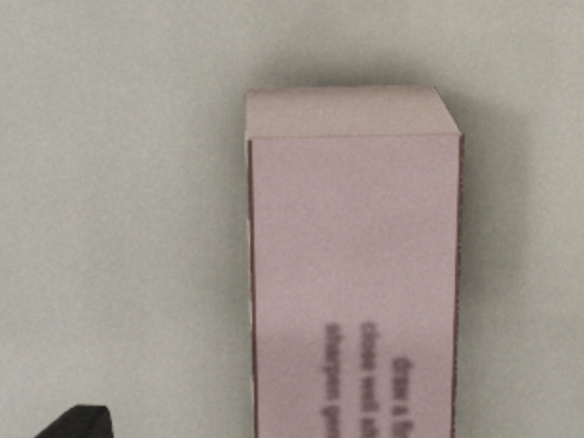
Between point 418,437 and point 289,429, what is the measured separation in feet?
0.044

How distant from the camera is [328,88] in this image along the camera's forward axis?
0.486ft

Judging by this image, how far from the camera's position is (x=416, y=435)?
0.463 feet

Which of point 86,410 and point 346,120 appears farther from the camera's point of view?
point 346,120

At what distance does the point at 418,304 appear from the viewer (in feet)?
0.447

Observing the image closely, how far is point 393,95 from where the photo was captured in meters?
0.145

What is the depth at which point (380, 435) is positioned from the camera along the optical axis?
0.141 m

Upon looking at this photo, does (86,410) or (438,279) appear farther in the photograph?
(438,279)

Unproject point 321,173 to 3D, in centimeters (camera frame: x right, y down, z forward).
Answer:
(0.3, -0.4, 13.1)

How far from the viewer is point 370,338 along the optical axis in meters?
0.137

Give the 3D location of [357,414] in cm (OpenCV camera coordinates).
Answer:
(0.7, 2.0, 14.0)

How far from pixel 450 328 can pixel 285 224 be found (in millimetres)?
20

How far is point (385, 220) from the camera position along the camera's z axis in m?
0.133

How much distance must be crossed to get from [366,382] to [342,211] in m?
0.018

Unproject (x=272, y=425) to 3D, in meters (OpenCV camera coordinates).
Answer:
(-0.002, 0.021, 0.140)

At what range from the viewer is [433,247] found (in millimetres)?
134

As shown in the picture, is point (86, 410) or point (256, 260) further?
point (256, 260)

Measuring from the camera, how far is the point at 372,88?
0.148 m
